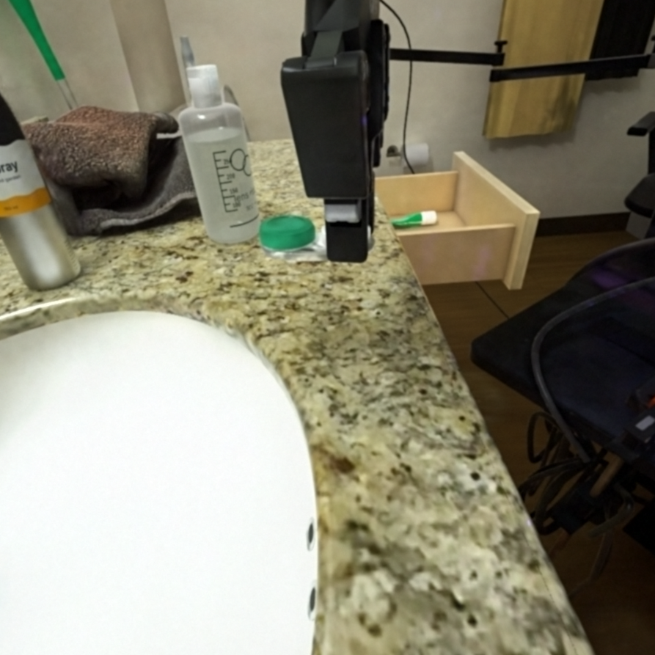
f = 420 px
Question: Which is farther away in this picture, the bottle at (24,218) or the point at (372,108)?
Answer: the bottle at (24,218)

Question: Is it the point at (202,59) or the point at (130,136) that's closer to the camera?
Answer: the point at (130,136)

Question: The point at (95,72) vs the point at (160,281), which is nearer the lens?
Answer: the point at (160,281)

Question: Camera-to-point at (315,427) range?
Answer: approx. 23.8cm

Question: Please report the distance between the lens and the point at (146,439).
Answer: approx. 37.1cm

